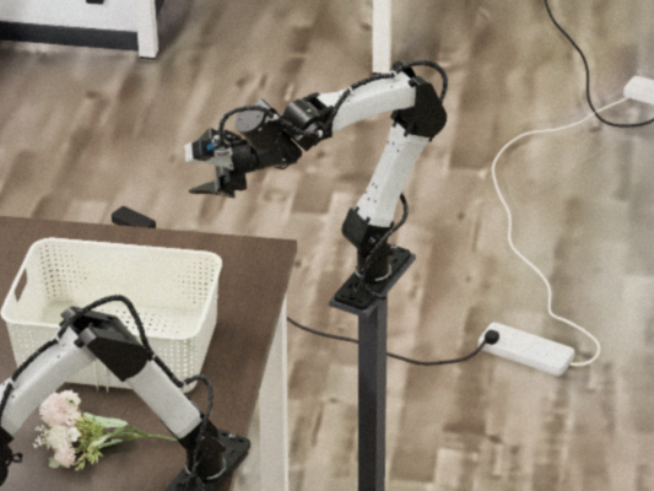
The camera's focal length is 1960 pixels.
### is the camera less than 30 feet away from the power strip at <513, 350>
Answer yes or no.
Yes.

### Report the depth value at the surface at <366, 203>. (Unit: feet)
12.1

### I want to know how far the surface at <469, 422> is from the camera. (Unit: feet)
15.2

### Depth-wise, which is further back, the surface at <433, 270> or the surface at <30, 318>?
surface at <433, 270>

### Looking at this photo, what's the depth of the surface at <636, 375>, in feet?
15.6

